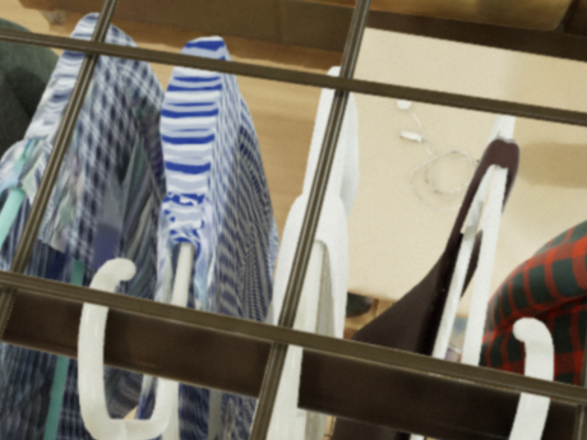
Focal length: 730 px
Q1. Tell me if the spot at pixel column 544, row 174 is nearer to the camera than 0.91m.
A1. no

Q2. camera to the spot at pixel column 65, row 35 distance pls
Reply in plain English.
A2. From the viewpoint of this photo, the spot at pixel column 65, row 35 is 1.94m away.

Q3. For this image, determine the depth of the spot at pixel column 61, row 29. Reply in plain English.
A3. From the lens, the spot at pixel column 61, row 29 is about 1.95m away.

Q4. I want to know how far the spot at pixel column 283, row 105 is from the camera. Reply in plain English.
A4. The spot at pixel column 283, row 105 appears at a camera distance of 1.84m.

